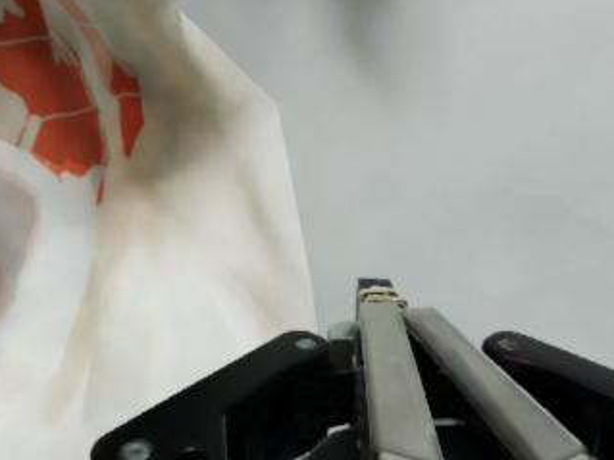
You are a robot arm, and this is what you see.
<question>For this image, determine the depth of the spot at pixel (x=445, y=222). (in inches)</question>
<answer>I'd estimate 10.4 in.</answer>
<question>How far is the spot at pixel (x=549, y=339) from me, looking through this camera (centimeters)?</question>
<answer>The spot at pixel (x=549, y=339) sits about 29.1 cm away.</answer>
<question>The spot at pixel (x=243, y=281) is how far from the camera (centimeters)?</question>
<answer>Close to 18.4 cm.</answer>
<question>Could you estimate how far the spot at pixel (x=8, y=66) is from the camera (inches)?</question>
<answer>It's roughly 9.0 in from the lens.</answer>
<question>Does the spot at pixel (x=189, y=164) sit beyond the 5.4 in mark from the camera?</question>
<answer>Yes</answer>
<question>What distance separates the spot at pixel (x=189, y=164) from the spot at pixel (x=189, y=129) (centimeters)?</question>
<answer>Around 1.3 cm, point to point.</answer>
